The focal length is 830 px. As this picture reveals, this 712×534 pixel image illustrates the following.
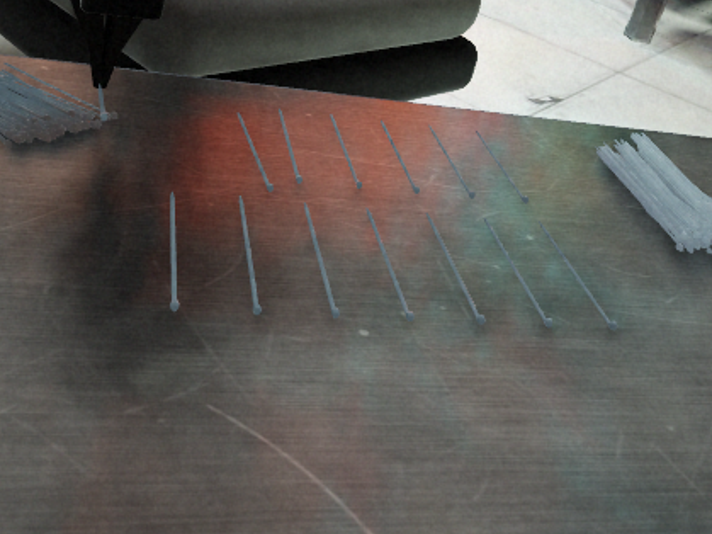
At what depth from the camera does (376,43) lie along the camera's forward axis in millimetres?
880

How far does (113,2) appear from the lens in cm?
41.6

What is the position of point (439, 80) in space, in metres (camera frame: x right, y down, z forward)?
(0.100, -0.224, 0.983)

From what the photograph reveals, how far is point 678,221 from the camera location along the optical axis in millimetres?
609

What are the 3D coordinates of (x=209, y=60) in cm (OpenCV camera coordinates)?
(-13.0, -18.3, 72.3)

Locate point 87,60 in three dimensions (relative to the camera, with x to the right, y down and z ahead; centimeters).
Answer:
(-25.1, -19.3, 76.0)

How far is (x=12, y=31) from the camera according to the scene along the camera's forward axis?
844mm

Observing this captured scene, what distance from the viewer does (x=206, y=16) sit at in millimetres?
698

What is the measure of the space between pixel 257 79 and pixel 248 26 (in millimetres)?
62

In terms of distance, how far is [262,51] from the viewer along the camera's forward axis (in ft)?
2.500

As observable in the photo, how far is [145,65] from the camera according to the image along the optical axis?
71.9cm

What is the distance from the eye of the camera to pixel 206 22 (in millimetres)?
699

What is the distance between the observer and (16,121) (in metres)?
0.530
